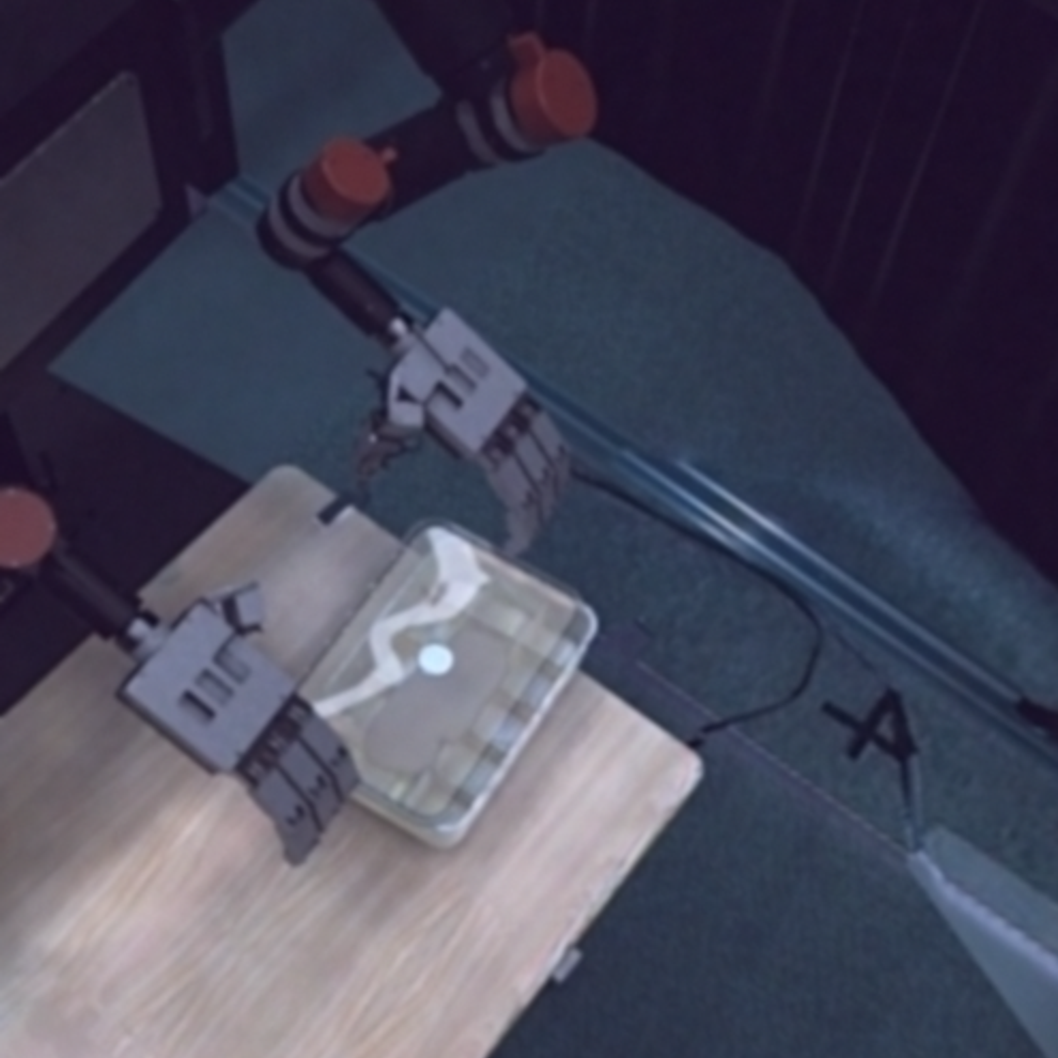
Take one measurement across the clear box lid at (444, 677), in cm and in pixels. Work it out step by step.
Real size ≈ 21.1 cm
Edge pixels: (346, 611), (514, 724)
Apparent size = √((514 - 346)² + (724 - 611)²) = 202 px
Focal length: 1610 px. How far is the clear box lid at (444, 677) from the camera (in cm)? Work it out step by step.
Depth = focal length · real size / apparent size = 1610 · 21.1 / 202 = 168.2 cm
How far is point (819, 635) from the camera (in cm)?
244.5
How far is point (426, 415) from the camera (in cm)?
156.7
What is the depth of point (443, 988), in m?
1.573
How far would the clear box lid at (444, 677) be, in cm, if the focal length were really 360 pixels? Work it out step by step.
Depth = focal length · real size / apparent size = 360 · 21.1 / 202 = 37.6 cm
